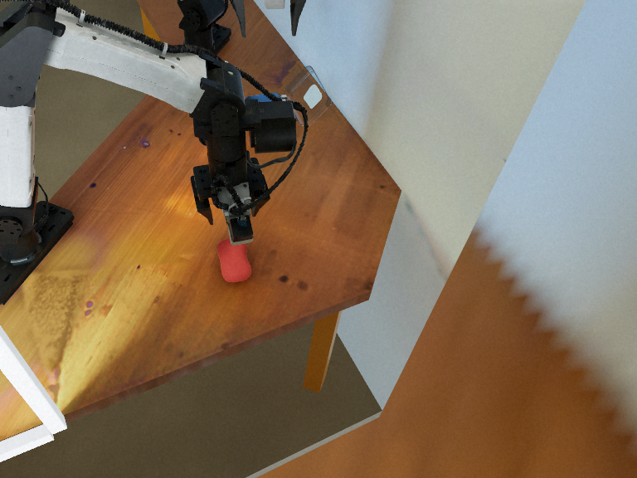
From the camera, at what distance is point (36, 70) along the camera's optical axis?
642 millimetres

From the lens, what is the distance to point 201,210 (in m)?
0.88

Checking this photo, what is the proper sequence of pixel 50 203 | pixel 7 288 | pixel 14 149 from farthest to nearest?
pixel 50 203 > pixel 7 288 > pixel 14 149

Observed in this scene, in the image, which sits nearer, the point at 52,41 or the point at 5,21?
the point at 52,41

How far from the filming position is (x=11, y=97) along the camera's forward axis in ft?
2.18

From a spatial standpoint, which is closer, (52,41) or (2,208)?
(52,41)

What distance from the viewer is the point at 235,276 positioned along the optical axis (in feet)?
3.14

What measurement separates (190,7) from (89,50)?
0.61 meters

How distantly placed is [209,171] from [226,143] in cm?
8.8

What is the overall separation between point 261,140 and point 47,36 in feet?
0.97

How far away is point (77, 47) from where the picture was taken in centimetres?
64.6

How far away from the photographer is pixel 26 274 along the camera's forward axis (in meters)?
0.93

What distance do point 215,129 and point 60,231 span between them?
0.39 m

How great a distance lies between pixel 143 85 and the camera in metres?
0.71

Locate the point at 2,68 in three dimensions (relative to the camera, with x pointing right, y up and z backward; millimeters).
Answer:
(-347, 187, -634)

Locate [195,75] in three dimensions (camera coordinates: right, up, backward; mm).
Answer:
(-152, 202, -712)

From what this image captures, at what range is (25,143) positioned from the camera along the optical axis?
0.75 metres

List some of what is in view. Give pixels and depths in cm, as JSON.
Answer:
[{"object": "red soap bar", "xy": [237, 255], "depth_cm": 98.1}]
